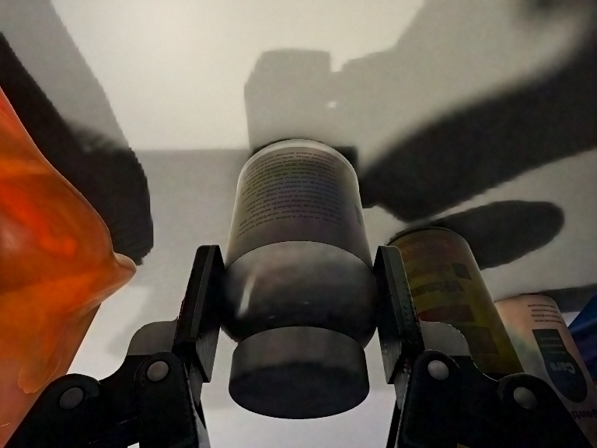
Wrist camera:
From the viewpoint of this photo, point [452, 322] is 158 mm away.
The distance from the camera to point [455, 26] comes out to 134 mm.
Point [16, 363] has a depth from the camera of 163 mm.
Seen from the camera, point [43, 54] lies at a depth of 141 mm.
Out of point [592, 26] and point [67, 166], closest to the camera is point [592, 26].
